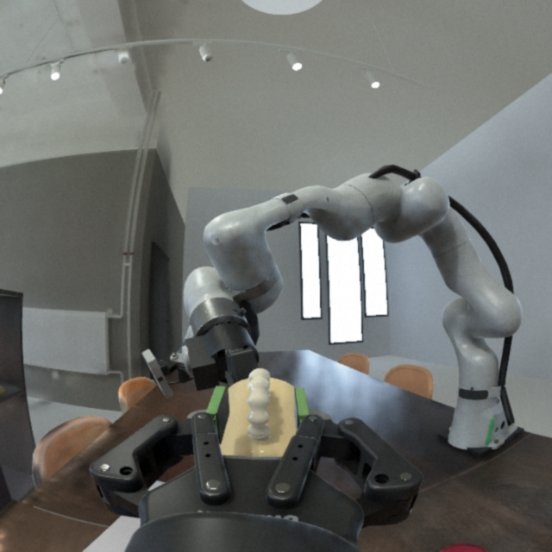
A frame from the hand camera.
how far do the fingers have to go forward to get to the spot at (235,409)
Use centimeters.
3.8
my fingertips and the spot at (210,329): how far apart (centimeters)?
22.3
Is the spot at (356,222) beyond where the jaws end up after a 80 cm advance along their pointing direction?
No
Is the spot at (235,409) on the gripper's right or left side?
left
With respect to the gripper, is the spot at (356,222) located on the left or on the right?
right
